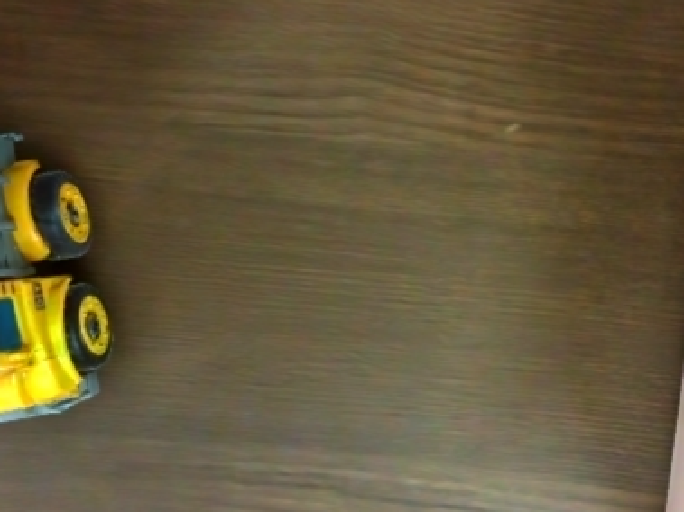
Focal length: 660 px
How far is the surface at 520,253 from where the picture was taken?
0.254 m, roughly.

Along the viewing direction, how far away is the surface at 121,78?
Around 0.264 m.

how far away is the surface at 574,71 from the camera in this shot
Depth: 0.254 m.

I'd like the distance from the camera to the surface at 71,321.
Close to 0.231 m.

